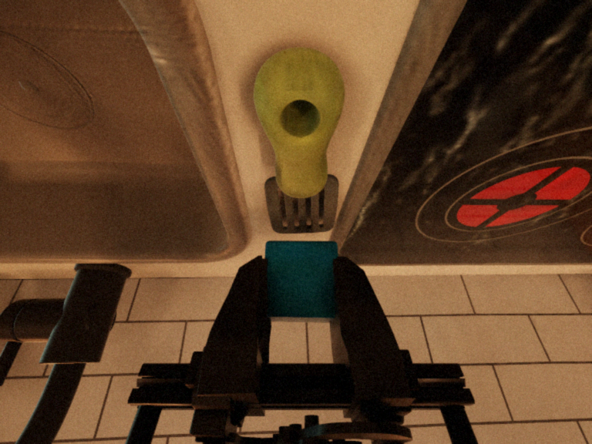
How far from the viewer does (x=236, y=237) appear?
0.473ft

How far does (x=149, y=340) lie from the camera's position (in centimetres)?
19.9

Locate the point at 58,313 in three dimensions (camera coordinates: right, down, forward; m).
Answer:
(-0.160, 0.061, 0.168)

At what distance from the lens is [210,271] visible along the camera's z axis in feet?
0.698

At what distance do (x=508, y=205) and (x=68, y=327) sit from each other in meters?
0.268

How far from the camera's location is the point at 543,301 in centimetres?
23.0

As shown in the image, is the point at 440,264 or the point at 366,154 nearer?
the point at 366,154

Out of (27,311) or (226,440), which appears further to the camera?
(27,311)

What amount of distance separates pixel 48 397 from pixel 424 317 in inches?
10.62

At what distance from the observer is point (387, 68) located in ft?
0.224

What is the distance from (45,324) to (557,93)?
0.913ft

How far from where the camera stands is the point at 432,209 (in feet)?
0.410

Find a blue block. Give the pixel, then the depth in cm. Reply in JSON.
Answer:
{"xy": [312, 302], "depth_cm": 9.1}

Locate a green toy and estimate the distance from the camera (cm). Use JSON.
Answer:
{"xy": [301, 90], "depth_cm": 5.4}

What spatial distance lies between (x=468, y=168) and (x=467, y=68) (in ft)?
0.148

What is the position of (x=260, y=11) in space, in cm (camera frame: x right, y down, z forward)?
(-0.8, -4.8, 5.7)

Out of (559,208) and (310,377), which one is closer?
(310,377)

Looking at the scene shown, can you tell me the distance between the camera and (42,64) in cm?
12.7

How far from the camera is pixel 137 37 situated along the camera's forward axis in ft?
0.387
